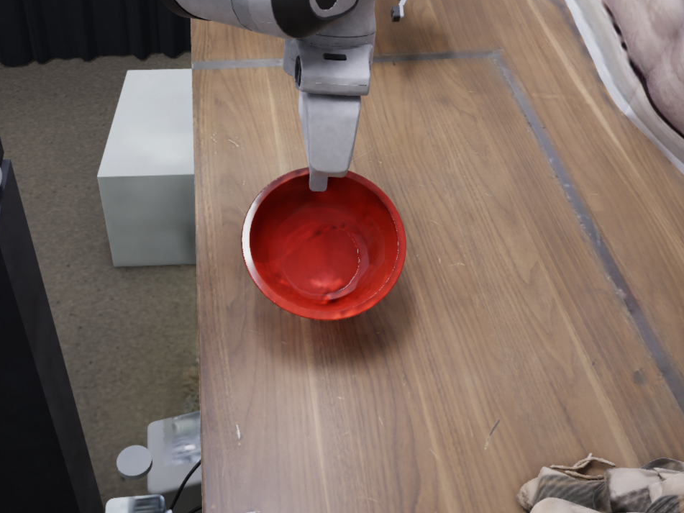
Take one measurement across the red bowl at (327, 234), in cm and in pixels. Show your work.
Real size ≈ 16.7 cm
Edge pixels: (240, 237), (405, 251)
Size in pixels = √((405 - 240)² + (251 - 237)²) = 166 px
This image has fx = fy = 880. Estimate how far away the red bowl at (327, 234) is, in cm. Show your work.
Depth = focal length · real size / size in pixels = 880 · 16.7 / 166 = 88.5 cm
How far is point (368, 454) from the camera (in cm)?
82.2
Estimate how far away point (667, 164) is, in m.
1.150
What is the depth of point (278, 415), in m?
0.853
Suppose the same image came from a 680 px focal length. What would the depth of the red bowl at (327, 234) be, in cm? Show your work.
Depth = focal length · real size / size in pixels = 680 · 16.7 / 166 = 68.4 cm
